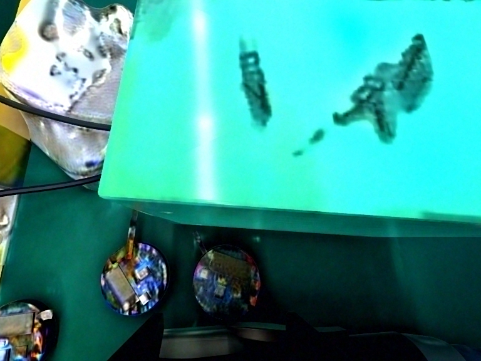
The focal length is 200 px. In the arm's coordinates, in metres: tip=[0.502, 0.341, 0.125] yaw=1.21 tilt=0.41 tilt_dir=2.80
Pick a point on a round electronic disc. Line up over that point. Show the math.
Round electronic disc: at (233, 280)
Going straight down, the gripper lands at: (222, 301)
Offset right in the picture ≈ 0.007 m
Offset up in the picture ≈ 0.012 m
Picture right, in the arm's axes = (cos(yaw), sin(yaw)) = (cos(1.21), sin(1.21)) = (0.353, 0.936)
Picture up, in the arm's axes = (-sin(yaw), cos(yaw)) = (-0.936, 0.353)
Move = offset right × picture right + offset up × picture up = 0.007 × (0.353, 0.936) + 0.012 × (-0.936, 0.353) = (-0.009, 0.011) m
New position = tip + move = (0.502, 0.341) + (-0.009, 0.011) = (0.493, 0.352) m
Distance to move = √((-0.009)² + 0.011²) = 0.014 m
Lined up before moving (within 0.02 m)? 0.014 < 0.02, so yes
